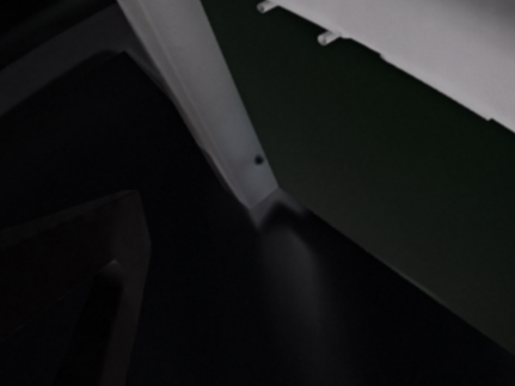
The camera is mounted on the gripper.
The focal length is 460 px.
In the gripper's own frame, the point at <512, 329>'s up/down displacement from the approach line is twenty-four centimetres down.
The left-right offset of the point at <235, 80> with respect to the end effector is eight centimetres to the left.
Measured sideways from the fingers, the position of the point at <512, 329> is sixteen centimetres to the right.
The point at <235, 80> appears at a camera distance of thirty-nine centimetres.
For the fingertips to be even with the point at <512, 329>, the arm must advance eighteen centimetres.
